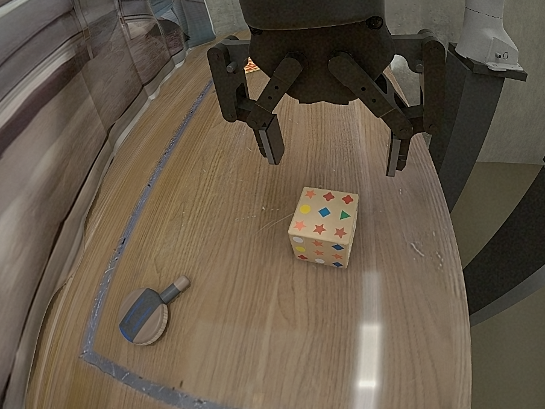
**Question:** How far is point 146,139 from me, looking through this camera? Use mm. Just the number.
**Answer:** 529

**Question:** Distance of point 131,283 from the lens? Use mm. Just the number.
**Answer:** 302

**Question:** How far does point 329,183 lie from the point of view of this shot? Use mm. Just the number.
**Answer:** 334

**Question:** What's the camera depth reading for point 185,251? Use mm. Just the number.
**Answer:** 316

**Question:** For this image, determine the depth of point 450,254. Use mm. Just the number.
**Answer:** 235

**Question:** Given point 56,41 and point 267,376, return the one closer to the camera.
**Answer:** point 267,376

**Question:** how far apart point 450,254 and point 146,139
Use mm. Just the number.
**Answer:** 604

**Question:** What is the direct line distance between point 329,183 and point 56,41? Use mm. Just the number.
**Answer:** 517

